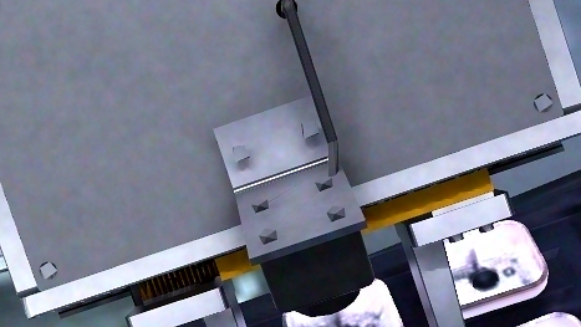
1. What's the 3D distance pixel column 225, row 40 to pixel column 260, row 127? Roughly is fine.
Looks like 2 cm.
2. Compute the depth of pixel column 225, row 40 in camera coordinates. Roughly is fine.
27 cm.
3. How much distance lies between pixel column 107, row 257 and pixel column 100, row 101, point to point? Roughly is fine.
About 4 cm apart.
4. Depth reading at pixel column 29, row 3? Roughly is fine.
It's about 27 cm away.
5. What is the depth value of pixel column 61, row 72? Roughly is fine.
I'd estimate 27 cm.
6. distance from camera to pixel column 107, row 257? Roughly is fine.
Estimated at 27 cm.
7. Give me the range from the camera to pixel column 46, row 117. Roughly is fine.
Its depth is about 27 cm.
